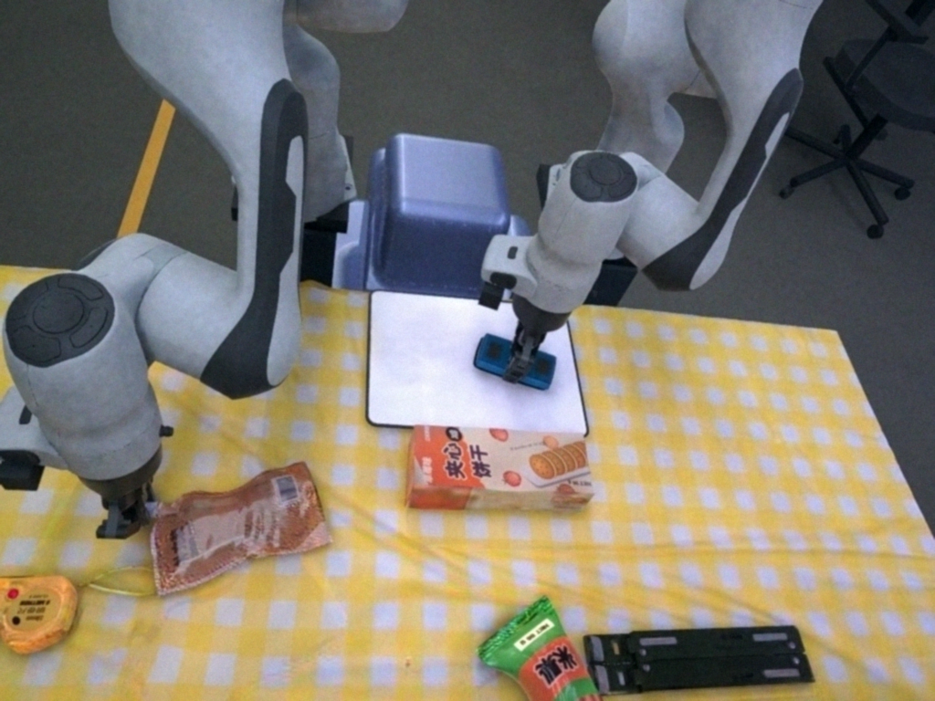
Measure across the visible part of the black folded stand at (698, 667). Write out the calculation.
Real size ≈ 6.5 cm
Edge pixels: (697, 629), (700, 690)
Apparent size = √((700 - 697)² + (690 - 629)²) = 61 px
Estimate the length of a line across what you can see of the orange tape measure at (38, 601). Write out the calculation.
Real size ≈ 6.9 cm
Edge pixels: (38, 575), (38, 650)
Apparent size = 650 - 575 = 75 px
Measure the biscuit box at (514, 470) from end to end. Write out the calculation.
Real size ≈ 22.5 cm
Edge pixels: (407, 466), (590, 474)
Apparent size = √((590 - 407)² + (474 - 466)²) = 183 px
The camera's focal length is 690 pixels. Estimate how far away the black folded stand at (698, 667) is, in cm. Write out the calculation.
Distance = focal length × real size / apparent size = 690 × 6.5 / 61 = 73.5 cm
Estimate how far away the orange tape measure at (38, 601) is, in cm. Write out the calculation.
Distance = focal length × real size / apparent size = 690 × 6.9 / 75 = 63.5 cm
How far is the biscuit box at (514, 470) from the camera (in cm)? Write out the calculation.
Distance = focal length × real size / apparent size = 690 × 22.5 / 183 = 84.8 cm
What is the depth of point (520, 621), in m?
0.74
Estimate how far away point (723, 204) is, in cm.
69.4
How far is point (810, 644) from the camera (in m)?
0.84
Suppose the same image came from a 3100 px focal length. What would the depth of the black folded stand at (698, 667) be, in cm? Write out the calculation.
Distance = focal length × real size / apparent size = 3100 × 6.5 / 61 = 330.3 cm
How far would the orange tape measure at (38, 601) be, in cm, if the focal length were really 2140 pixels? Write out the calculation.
Distance = focal length × real size / apparent size = 2140 × 6.9 / 75 = 196.9 cm
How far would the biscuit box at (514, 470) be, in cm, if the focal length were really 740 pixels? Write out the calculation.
Distance = focal length × real size / apparent size = 740 × 22.5 / 183 = 91.0 cm
